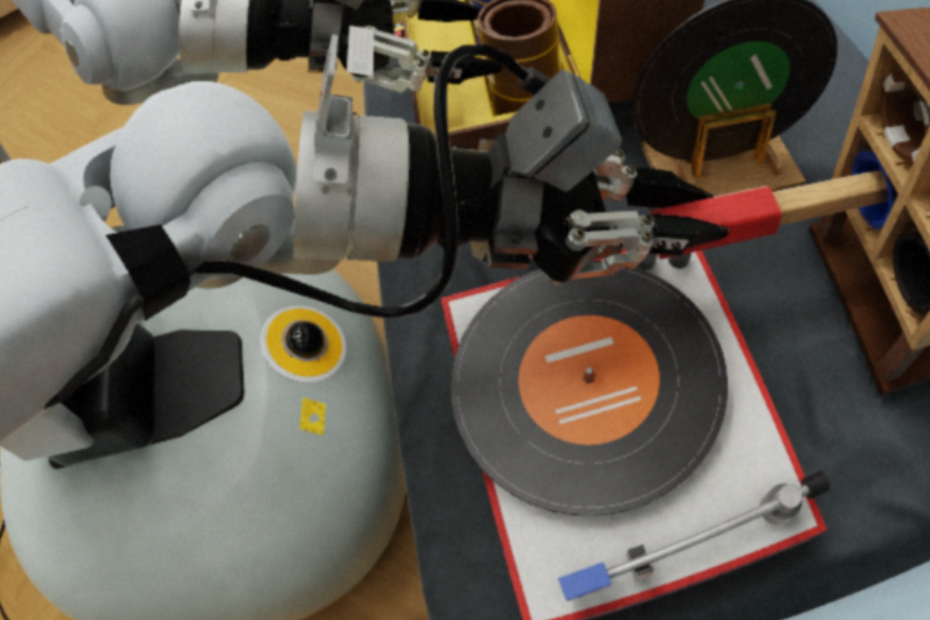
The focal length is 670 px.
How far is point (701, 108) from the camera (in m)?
0.497
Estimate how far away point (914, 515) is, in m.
0.403
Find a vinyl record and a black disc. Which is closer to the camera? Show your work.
Vinyl record: pixel (706, 53), depth ≈ 44.8 cm
Black disc: pixel (653, 450), depth ≈ 38.1 cm
Depths: 38.1 < 44.8
Closer to the camera: black disc
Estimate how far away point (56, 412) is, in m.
0.499
